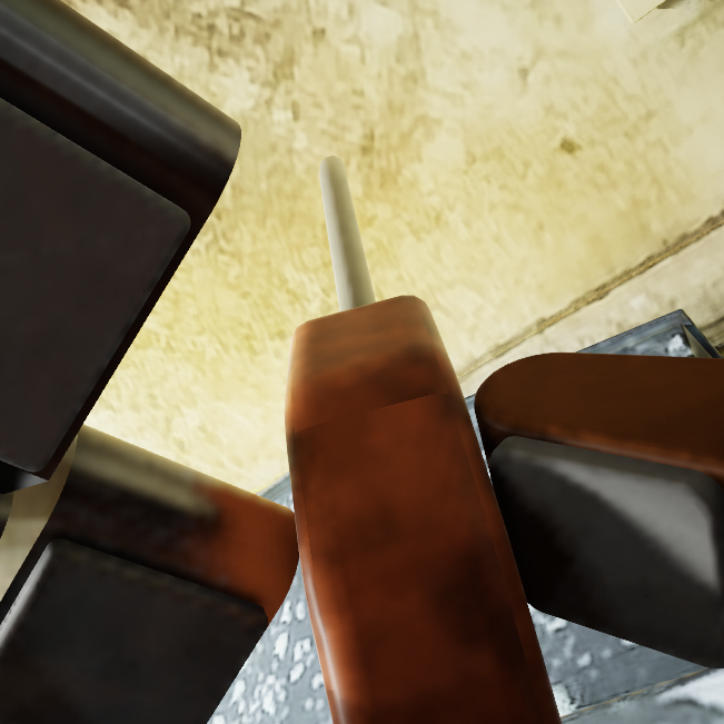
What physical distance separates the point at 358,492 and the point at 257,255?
0.517 m

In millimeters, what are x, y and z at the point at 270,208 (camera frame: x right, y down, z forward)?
(-59, -99, 570)

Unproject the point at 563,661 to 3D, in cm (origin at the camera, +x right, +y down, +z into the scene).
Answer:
(8.1, 12.1, 36.1)

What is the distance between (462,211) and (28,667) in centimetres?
50.5

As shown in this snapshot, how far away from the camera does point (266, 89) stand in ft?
1.685

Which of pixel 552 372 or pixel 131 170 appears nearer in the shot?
pixel 131 170

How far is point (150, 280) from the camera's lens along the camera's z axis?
65 millimetres

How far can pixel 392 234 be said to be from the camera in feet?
1.906

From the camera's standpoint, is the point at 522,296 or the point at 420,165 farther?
the point at 522,296

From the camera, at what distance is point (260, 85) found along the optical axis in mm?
512

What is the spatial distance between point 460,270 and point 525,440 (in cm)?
51.6

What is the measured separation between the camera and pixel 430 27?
487 mm

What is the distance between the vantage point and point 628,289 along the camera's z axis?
60.2 cm

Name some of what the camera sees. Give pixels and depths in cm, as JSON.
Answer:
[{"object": "orange air blow gun", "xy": [458, 646], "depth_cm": 8.2}]

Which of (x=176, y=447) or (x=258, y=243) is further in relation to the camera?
(x=176, y=447)

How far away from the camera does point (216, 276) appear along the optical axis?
1.996ft

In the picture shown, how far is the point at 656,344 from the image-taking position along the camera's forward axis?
0.443 meters

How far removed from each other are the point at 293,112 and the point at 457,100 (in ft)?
0.320
